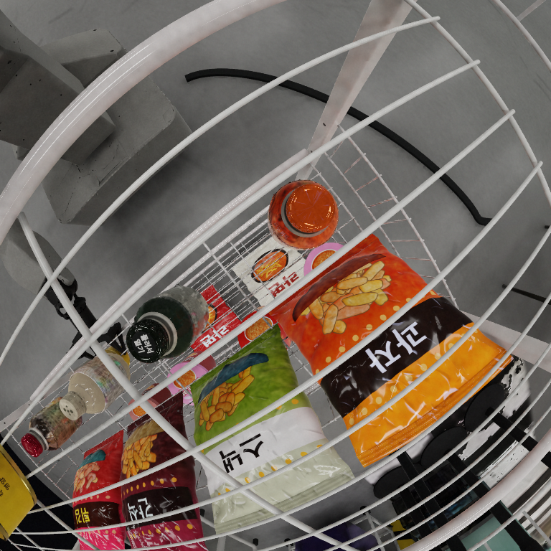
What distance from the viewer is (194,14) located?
0.159ft

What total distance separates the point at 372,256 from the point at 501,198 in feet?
3.862

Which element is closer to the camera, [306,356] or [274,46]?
[306,356]

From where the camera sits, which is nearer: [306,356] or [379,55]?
[379,55]

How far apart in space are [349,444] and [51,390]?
3.689 ft

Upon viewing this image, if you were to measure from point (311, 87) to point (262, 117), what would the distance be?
236 mm

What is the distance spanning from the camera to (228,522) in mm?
185

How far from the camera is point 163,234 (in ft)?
2.965

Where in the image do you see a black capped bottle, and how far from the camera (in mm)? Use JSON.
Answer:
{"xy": [170, 307], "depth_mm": 241}

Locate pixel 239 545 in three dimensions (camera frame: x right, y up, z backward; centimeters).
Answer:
(-23.0, -171.8, -109.0)

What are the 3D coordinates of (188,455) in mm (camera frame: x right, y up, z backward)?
(-28, -58, -71)

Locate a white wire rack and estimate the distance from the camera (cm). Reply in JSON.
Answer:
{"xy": [125, 74], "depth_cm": 5.2}

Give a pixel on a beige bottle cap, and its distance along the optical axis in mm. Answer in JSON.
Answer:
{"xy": [69, 407], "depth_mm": 215}

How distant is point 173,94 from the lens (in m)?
0.847

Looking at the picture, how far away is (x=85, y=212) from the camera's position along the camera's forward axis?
0.671 meters

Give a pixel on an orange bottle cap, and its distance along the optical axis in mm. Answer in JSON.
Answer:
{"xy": [300, 211], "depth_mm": 198}

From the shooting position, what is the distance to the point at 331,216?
0.653 ft

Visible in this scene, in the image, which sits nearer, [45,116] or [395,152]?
[45,116]

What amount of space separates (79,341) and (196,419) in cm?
22.5

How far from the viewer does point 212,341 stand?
84.6 centimetres

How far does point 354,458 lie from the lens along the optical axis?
3.325 ft
